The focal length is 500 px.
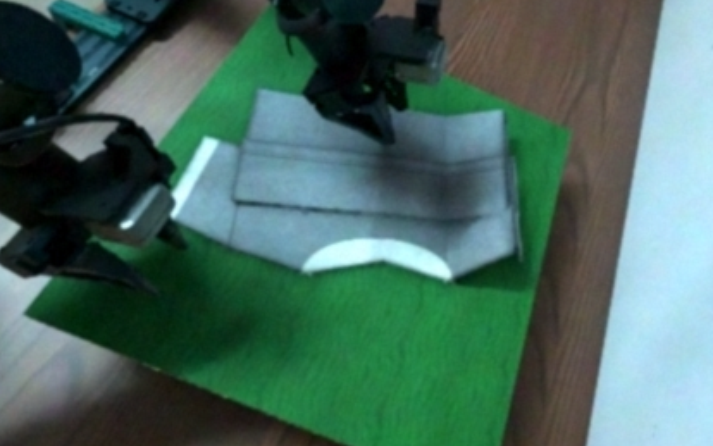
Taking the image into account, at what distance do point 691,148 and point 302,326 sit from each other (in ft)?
1.804

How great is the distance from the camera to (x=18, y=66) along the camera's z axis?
30.1 centimetres

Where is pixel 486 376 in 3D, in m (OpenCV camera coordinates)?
(0.133, 0.151, 0.500)

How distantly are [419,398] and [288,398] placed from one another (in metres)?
0.120

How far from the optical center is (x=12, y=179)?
0.362 m

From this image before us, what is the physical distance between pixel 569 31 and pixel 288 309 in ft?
2.414

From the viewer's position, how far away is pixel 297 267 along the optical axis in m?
0.516

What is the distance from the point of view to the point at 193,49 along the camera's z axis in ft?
2.428

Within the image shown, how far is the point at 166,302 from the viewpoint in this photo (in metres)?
0.495

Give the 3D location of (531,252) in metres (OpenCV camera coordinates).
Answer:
(0.205, 0.033, 0.559)

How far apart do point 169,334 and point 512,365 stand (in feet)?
1.068

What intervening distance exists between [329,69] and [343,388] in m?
0.292

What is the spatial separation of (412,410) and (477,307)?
0.122 m

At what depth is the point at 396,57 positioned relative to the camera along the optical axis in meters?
0.412

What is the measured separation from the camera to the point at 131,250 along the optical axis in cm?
51.0

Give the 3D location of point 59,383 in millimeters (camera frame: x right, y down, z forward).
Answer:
(-284, 154, 561)

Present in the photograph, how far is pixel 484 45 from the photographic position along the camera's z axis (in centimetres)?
82.4

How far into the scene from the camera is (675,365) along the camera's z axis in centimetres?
48.3
